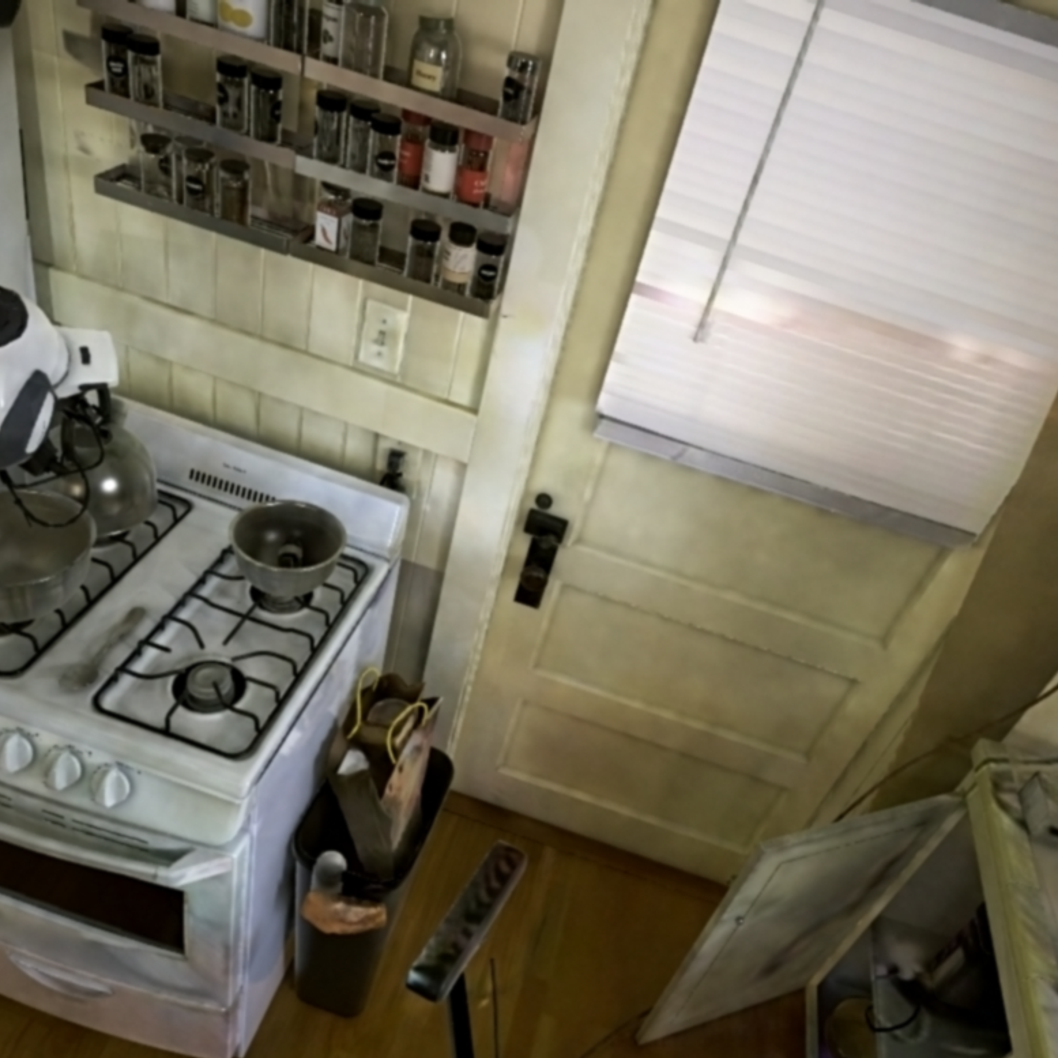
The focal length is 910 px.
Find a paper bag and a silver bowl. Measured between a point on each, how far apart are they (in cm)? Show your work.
Paper bag: at (381, 760), depth ~ 155.9 cm
Silver bowl: at (256, 556), depth ~ 148.2 cm
Offset in the image plane ~ 39.7 cm
Depth offset = 155.9 - 148.2 = 7.7 cm
Total distance = sqrt(offset in the image plane**2 + depth offset**2) = sqrt(39.7**2 + 7.7**2) = 40.4 cm
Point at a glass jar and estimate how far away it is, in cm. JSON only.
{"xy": [360, 55], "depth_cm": 117.8}
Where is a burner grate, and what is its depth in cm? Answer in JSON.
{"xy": [100, 595], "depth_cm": 139.0}
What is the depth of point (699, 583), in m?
1.806
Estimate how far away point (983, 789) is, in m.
1.598
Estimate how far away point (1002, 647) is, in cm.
153.4
